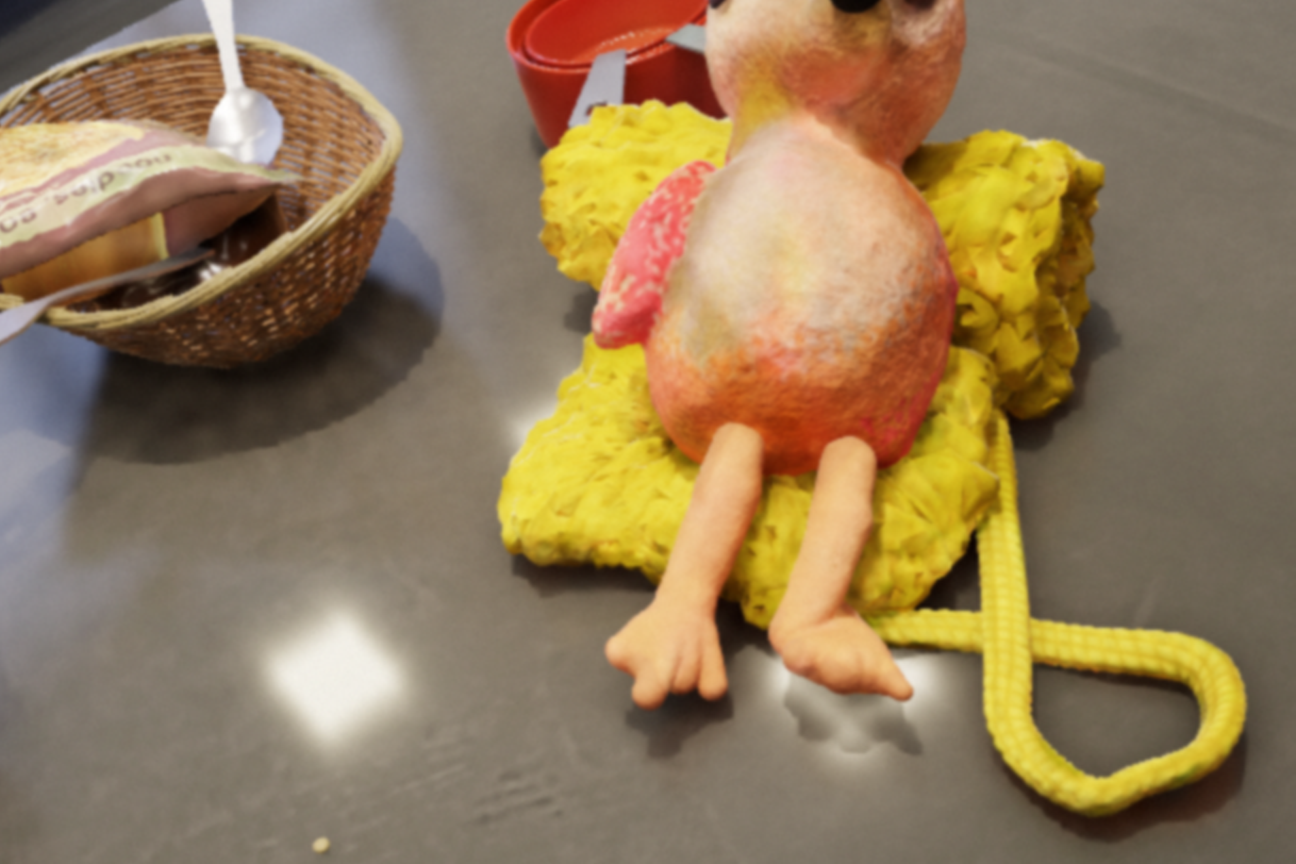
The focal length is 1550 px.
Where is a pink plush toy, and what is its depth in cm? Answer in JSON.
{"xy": [796, 330], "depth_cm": 41.1}
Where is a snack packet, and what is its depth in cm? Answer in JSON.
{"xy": [15, 222], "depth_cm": 58.1}
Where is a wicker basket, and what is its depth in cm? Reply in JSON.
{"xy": [226, 341], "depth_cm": 56.5}
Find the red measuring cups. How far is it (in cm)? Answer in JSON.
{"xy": [539, 81], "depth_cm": 62.0}
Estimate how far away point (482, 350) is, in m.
0.578
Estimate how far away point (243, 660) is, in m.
0.498
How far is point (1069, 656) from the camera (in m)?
0.406
